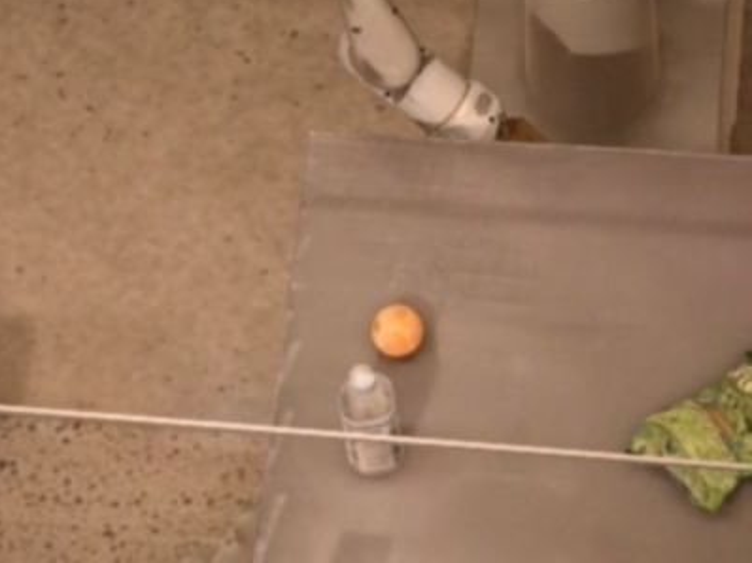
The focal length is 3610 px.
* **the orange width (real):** 0.06m
